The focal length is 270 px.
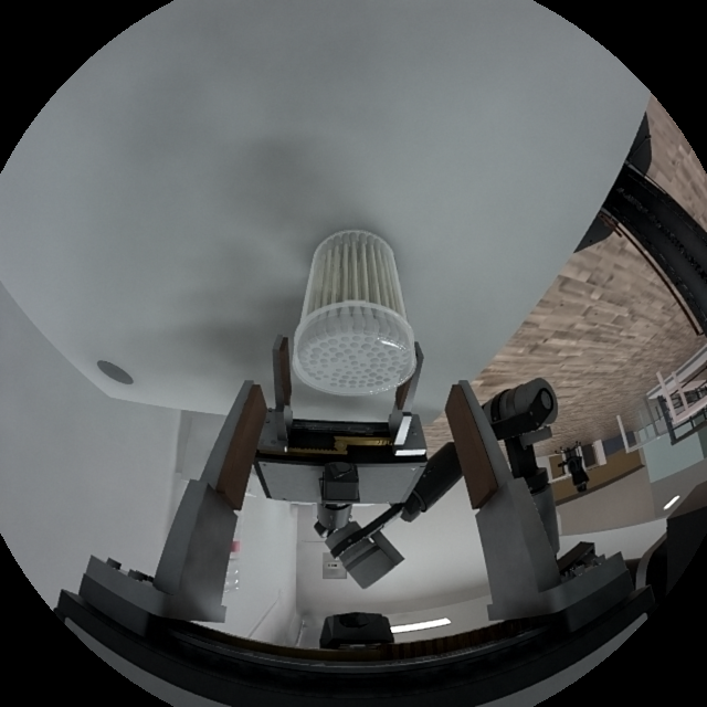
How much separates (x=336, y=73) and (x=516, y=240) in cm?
14.2

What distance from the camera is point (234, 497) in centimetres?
6.9

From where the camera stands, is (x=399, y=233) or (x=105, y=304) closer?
(x=399, y=233)

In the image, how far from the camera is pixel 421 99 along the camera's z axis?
8.3cm

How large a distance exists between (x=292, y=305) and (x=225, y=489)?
0.507 ft

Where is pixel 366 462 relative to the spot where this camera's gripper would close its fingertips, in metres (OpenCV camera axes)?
(0.009, 0.067, 0.095)

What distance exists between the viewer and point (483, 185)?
0.117 m

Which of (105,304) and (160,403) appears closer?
(105,304)

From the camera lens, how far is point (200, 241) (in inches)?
5.76

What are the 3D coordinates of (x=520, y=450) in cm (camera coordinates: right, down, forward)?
(27.9, 16.1, 37.7)

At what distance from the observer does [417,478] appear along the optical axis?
0.219 m

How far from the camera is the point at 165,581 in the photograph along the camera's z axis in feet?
0.118

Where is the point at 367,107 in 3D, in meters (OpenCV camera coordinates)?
(0.006, -0.111, 0.088)

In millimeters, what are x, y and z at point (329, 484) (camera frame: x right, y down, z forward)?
(-16, 87, 168)

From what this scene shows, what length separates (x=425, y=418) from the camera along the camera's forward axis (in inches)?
15.77

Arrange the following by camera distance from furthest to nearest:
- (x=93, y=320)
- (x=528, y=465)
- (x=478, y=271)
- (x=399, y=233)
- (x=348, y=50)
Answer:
1. (x=528, y=465)
2. (x=93, y=320)
3. (x=478, y=271)
4. (x=399, y=233)
5. (x=348, y=50)

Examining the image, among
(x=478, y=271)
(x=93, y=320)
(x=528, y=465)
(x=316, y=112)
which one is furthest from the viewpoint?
(x=528, y=465)

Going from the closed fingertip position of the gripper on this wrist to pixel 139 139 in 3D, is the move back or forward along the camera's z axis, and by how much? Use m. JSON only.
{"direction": "back", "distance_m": 0.024}

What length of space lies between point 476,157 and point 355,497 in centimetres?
22.0

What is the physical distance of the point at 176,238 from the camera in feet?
0.463

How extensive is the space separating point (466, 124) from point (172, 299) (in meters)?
0.234

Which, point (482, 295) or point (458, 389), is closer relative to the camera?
point (458, 389)

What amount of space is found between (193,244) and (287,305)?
0.273 ft

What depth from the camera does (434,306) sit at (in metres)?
0.200

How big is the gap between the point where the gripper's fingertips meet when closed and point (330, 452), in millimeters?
110

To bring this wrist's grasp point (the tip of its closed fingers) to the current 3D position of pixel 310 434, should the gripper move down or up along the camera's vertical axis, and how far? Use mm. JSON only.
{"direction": "down", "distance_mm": 49}

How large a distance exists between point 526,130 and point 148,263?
25.3cm
